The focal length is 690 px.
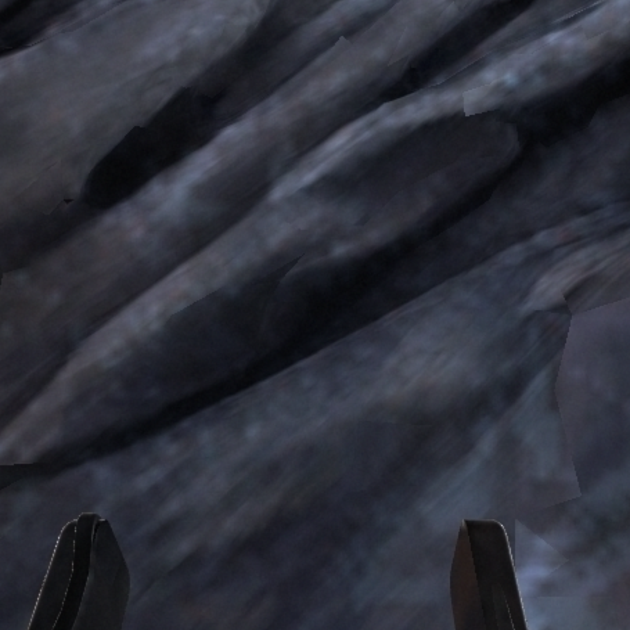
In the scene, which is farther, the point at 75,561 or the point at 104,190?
the point at 104,190

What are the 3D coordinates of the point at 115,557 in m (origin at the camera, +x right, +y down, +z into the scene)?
(-0.034, 0.041, 0.118)

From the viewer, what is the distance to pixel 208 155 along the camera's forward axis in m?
0.258

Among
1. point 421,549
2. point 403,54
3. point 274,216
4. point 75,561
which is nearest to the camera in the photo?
point 75,561

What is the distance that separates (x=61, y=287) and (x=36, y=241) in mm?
18

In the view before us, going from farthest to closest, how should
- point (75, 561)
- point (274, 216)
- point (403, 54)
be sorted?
point (403, 54)
point (274, 216)
point (75, 561)

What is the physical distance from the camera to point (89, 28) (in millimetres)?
240

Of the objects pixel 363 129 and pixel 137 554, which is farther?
pixel 363 129

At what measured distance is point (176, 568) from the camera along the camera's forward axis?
0.210 m

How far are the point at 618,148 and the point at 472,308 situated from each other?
0.079m

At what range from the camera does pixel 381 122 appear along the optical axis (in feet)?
0.778

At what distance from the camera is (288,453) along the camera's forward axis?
8.32 inches

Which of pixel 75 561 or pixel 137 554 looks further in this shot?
pixel 137 554

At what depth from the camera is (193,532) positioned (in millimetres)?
209

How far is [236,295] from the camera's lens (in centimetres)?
23.3

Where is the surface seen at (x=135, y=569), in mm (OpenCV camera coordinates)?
(-54, 76, 208)

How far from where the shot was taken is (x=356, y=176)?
0.773ft

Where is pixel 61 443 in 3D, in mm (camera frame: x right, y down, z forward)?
(-84, 43, 232)

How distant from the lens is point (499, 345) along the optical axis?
0.712 feet

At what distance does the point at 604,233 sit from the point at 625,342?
4.3cm

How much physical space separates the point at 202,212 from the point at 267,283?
0.037 m

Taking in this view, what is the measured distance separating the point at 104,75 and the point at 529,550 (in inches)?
7.97

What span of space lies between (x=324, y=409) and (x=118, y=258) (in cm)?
9.4
